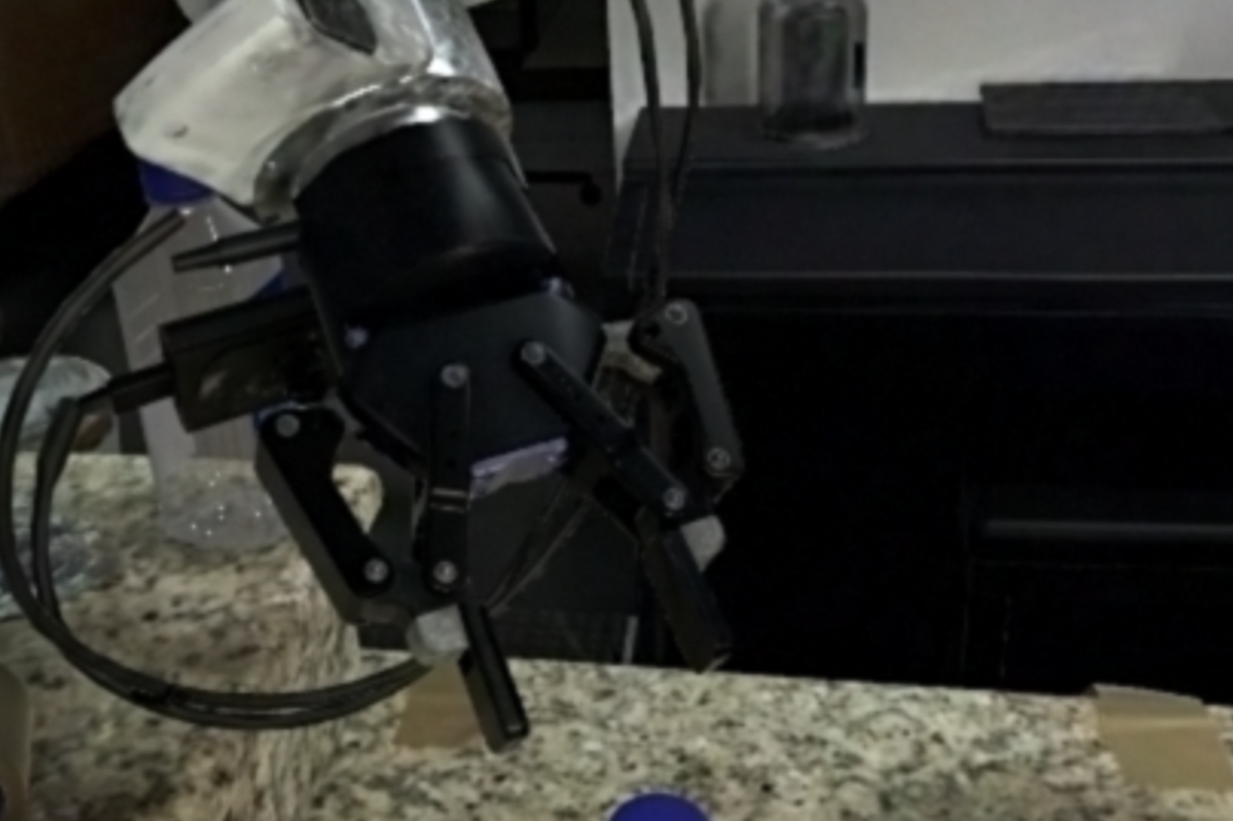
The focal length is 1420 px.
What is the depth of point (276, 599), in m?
0.598
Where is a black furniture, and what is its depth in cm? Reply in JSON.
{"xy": [1075, 468], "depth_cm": 149.7}
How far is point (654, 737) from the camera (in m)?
0.670
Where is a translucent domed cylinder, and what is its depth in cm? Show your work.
Location: (788, 105)
Endpoints: (757, 56), (854, 56)
Apparent size = 854 - 757 = 97 px
Physical size ≈ 10.4 cm
Depth = focal length × physical size / apparent size = 1420 × 10.4 / 97 = 152.2 cm
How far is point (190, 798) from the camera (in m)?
0.498
